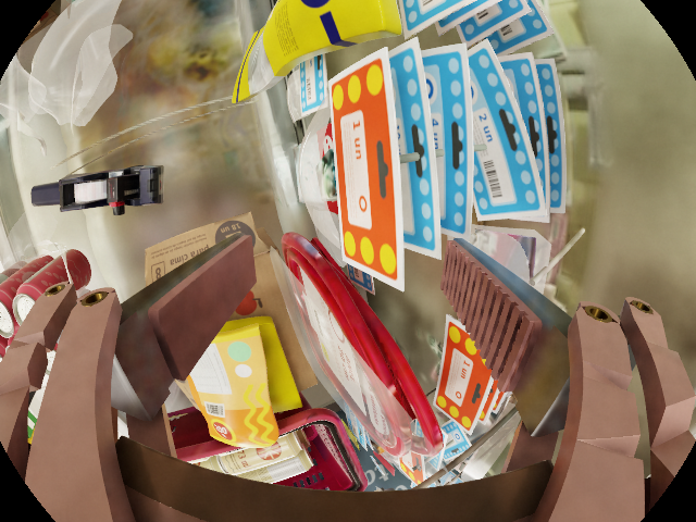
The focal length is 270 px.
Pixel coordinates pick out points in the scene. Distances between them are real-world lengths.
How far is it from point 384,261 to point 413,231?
29 mm

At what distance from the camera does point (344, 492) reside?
17 millimetres

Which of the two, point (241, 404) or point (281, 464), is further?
point (281, 464)

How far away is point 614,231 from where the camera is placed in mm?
128

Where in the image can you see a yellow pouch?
(274, 60)

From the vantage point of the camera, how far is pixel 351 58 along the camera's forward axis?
342mm

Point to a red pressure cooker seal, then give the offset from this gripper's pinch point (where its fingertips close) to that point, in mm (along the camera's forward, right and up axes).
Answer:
(315, 328), offset (56, -20, -45)

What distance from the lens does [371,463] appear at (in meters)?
0.51

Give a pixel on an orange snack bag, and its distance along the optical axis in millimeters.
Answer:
(234, 405), 258 millimeters

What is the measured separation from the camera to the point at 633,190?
105 millimetres

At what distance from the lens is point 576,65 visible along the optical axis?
0.343ft

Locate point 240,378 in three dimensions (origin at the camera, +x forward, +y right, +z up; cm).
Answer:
(25.7, -11.5, -12.7)

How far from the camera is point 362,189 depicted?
0.383 feet

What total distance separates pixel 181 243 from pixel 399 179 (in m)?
0.27

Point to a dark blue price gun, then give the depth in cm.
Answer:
[143, 177], 23.6 cm

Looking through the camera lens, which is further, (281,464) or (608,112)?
(281,464)

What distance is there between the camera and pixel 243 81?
0.729 ft

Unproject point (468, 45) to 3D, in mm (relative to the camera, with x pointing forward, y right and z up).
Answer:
(106, 67, 121)

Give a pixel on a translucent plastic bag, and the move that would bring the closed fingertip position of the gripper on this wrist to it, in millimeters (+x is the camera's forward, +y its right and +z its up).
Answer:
(92, 91), offset (37, -257, 167)

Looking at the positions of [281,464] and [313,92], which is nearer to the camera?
[313,92]

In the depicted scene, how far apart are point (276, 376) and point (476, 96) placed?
1.144 ft

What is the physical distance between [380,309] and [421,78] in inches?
21.57
